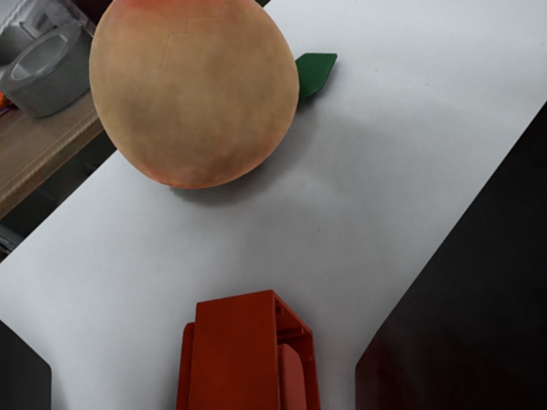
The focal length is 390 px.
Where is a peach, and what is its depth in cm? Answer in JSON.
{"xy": [167, 97], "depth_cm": 11.1}
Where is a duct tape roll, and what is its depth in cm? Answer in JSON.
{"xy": [30, 80], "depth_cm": 41.1}
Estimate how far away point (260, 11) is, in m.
0.126
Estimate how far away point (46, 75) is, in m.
0.407
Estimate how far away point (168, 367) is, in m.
0.122
